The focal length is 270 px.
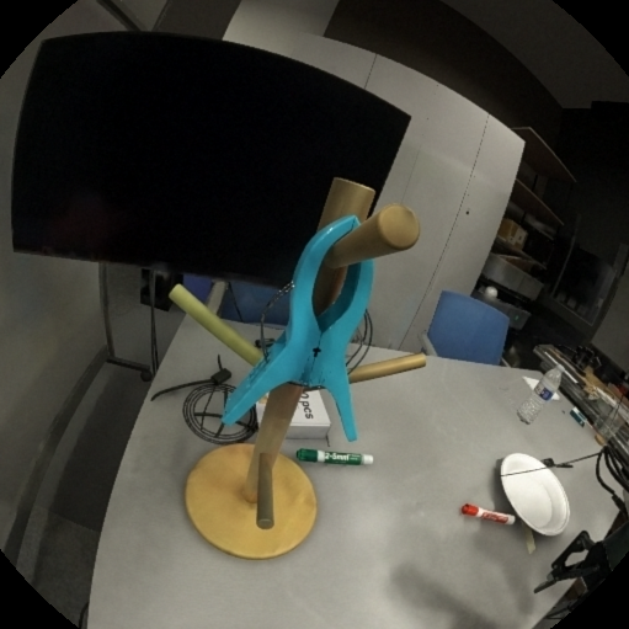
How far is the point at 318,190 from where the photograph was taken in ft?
1.284

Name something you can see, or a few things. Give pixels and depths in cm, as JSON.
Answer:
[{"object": "clear water bottle", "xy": [553, 377], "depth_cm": 51.9}, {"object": "green marker", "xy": [363, 460], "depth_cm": 36.6}, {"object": "blue clip", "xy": [298, 345], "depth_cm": 12.2}, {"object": "white plate", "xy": [543, 494], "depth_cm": 34.4}, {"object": "wooden stand", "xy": [264, 489], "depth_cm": 16.0}]

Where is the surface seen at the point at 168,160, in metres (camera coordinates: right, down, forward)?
(-0.207, -0.217, 0.301)

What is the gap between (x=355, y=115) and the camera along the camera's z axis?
33.4cm

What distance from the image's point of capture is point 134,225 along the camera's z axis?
0.335m

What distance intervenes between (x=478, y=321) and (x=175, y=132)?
52.86 inches

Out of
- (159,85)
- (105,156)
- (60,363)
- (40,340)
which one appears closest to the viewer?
(159,85)

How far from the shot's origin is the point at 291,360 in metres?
0.124

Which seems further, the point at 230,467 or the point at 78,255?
the point at 78,255

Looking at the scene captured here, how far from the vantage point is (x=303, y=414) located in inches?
15.63

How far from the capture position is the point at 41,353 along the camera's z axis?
57.0 cm

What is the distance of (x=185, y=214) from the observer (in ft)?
1.160

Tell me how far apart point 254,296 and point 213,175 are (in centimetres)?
72.2

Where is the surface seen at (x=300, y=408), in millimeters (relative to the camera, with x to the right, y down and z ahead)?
(-21, 147, 407)

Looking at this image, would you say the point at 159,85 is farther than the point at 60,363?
No

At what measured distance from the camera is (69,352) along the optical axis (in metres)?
0.758

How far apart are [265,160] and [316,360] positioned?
0.336 metres

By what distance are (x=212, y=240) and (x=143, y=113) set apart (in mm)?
230
